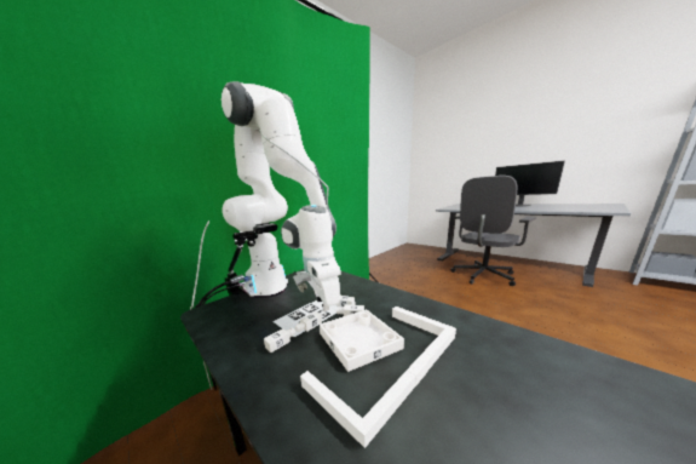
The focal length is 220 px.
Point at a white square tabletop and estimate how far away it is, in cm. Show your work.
Location: (366, 345)
Edge pixels: (331, 349), (387, 325)
Size in pixels = √((387 − 331)² + (349 − 325)²) = 61 px
True size ≈ 16.9 cm
Distance = focal length × true size / size in pixels = 220 × 16.9 / 61 = 61.0 cm
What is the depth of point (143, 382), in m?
1.165
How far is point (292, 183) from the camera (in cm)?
151.3
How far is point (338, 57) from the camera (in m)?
1.555
